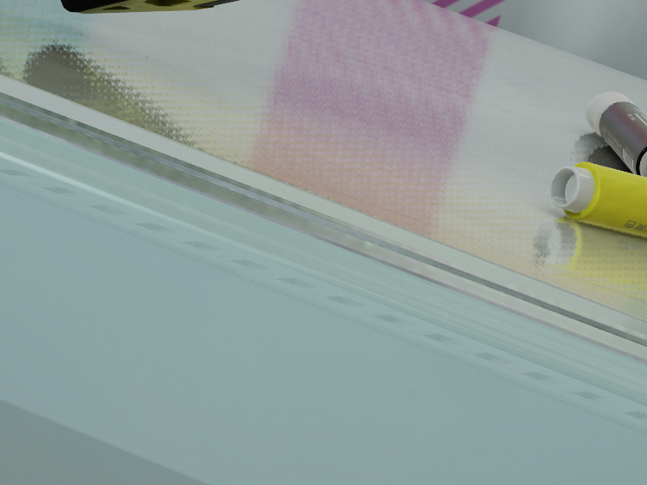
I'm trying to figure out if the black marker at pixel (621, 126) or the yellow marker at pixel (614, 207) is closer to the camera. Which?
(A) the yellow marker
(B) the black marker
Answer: A
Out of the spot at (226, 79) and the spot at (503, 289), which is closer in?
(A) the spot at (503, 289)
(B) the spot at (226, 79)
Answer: A
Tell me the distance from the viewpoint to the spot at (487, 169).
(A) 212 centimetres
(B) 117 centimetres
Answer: B
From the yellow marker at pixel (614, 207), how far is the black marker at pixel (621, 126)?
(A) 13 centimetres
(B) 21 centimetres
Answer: B
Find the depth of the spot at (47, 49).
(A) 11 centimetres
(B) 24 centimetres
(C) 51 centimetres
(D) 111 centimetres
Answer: D
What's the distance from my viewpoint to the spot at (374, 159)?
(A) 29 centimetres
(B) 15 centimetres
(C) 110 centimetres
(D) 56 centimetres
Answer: C
